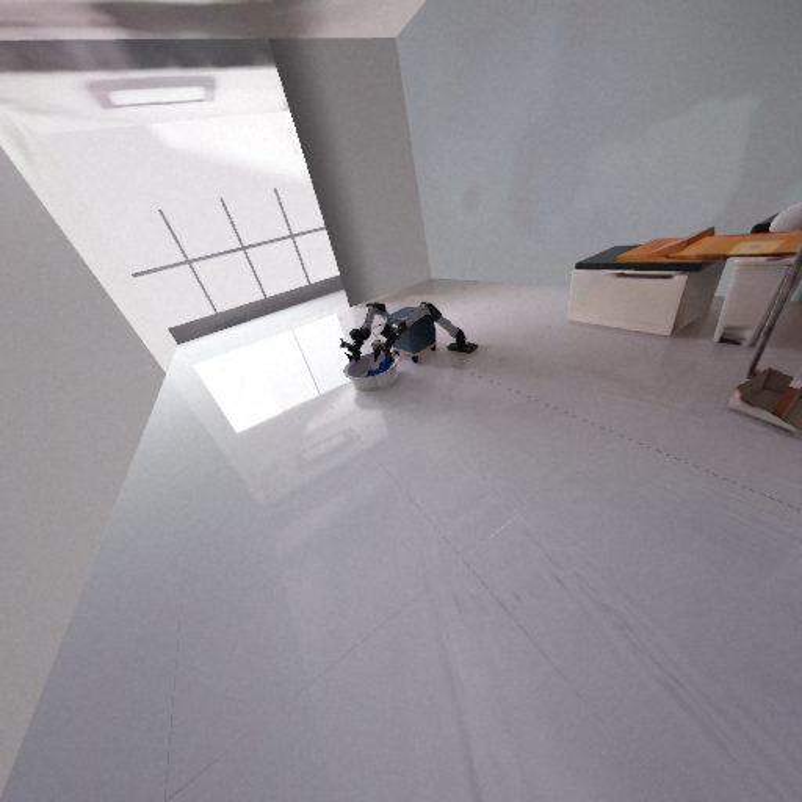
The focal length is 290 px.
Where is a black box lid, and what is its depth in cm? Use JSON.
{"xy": [608, 259], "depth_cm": 182.2}
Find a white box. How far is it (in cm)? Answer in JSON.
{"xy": [627, 301], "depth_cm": 174.2}
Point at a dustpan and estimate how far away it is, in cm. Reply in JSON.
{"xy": [754, 389], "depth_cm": 115.1}
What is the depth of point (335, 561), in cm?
95.4
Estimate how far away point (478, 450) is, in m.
1.233
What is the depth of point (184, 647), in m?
0.835
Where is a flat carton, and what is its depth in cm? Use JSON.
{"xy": [765, 246], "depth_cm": 123.2}
